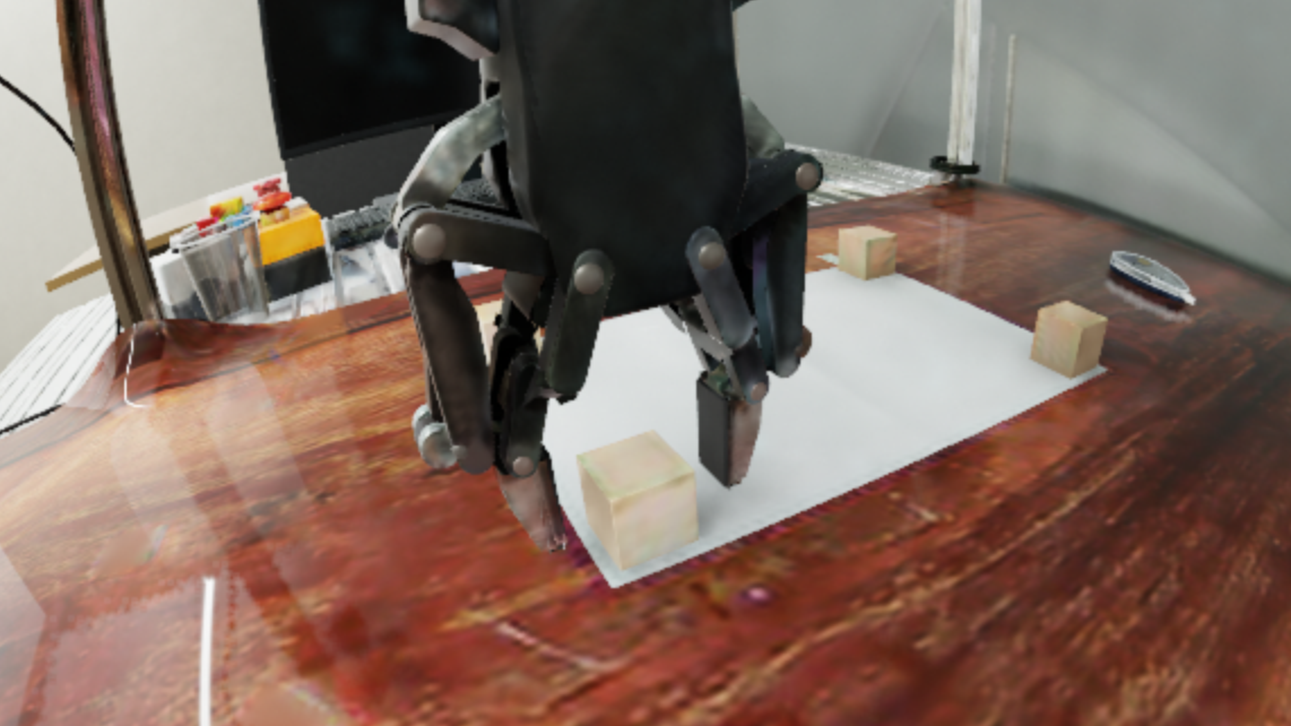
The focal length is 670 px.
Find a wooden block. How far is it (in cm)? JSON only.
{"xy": [638, 500], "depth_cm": 20.4}
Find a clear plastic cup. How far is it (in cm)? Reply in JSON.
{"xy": [231, 265], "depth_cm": 40.1}
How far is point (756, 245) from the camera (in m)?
0.188
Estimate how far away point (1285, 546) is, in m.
0.197
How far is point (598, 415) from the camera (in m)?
0.301
